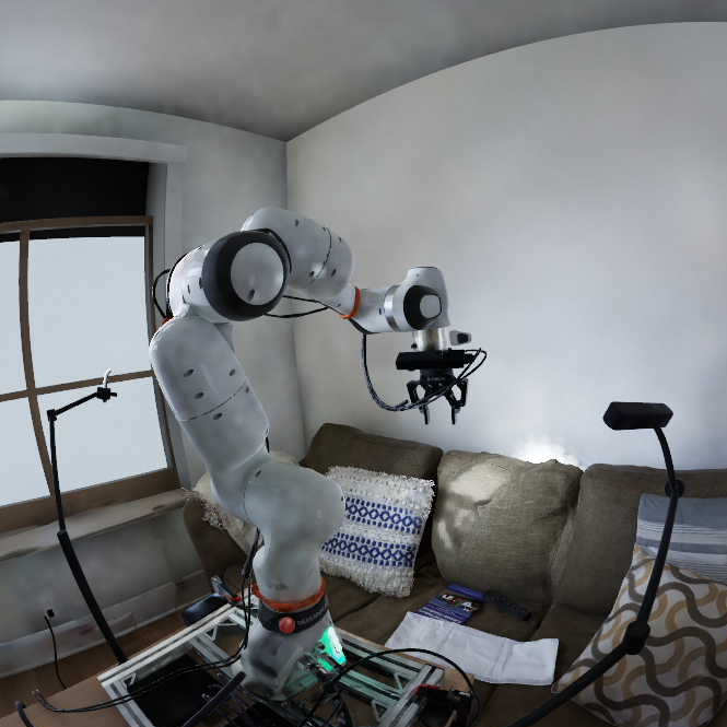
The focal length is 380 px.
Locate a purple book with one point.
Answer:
(456, 608)

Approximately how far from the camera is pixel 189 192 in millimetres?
1679

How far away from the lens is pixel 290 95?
157.1 centimetres

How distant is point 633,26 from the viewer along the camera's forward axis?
0.813 metres

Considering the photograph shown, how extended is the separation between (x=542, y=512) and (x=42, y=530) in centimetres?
212.7

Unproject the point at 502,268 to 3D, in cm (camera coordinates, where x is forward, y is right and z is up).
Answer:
(138.9, 53.3, 37.2)

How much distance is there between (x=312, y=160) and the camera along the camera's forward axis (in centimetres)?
197.4

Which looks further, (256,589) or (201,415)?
(256,589)

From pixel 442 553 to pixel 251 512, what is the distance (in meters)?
0.917

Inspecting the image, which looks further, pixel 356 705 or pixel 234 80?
pixel 234 80

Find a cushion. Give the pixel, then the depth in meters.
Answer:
[523, 530], 1.063 meters

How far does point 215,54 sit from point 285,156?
97.3 cm

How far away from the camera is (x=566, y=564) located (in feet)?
3.140

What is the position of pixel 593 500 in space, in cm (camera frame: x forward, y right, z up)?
(97.7, 70.0, -41.7)

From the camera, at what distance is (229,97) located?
1499 millimetres

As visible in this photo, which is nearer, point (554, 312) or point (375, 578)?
point (375, 578)

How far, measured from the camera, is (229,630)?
0.664m

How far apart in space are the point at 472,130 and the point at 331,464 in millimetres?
1568

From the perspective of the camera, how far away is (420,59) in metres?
1.316
